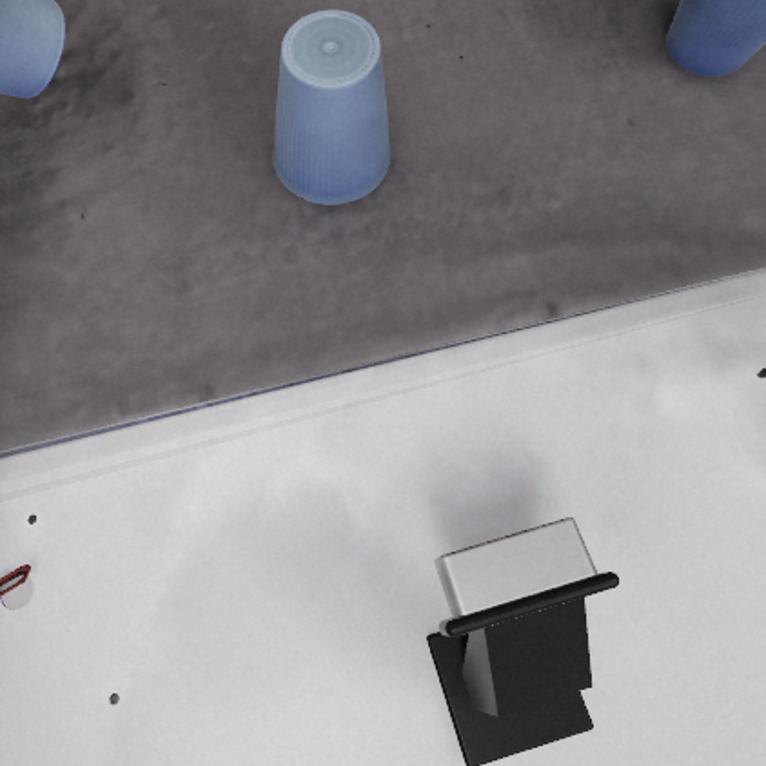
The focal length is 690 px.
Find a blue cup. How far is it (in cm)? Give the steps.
Pixel: (343, 133)
Endpoints: (331, 9), (331, 204)
Span in pixels = 204 − 9 = 195 px
Real span ≈ 12.7 cm
Depth = focal length × real span ÷ span in pixels = 690 × 12.7 ÷ 195 = 44.9 cm
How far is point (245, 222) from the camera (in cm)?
47.9
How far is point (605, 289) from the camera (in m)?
0.443
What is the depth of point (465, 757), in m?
0.334
